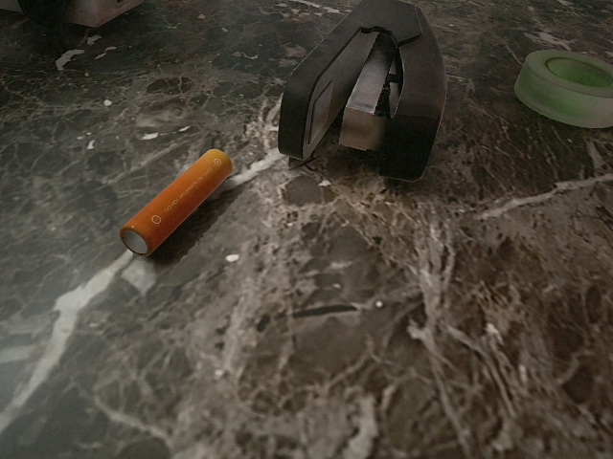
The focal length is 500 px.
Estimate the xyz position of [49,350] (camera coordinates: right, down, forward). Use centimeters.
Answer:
(-5.7, 2.7, 11.0)

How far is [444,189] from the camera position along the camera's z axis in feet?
0.561

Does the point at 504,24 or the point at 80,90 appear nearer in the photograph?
the point at 80,90

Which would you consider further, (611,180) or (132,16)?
(132,16)

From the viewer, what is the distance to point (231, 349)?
0.115m

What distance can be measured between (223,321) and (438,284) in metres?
0.060

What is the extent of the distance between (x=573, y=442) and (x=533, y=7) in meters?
0.319

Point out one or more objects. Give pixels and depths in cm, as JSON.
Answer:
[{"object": "black stapler", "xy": [410, 91], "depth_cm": 15.6}, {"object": "green tape roll", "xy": [569, 87], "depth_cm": 20.8}]

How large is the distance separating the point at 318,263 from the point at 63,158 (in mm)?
91

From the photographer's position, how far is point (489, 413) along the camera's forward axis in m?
0.110

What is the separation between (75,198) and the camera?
0.485ft

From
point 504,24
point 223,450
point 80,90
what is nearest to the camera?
point 223,450

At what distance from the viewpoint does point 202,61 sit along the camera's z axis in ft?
0.736

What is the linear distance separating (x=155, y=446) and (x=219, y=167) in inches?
3.23

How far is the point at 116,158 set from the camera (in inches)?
6.48

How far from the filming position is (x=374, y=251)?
0.145m

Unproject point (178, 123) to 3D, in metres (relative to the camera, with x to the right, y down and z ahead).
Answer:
(-0.047, -0.039, 0.184)

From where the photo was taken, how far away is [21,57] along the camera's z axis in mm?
209
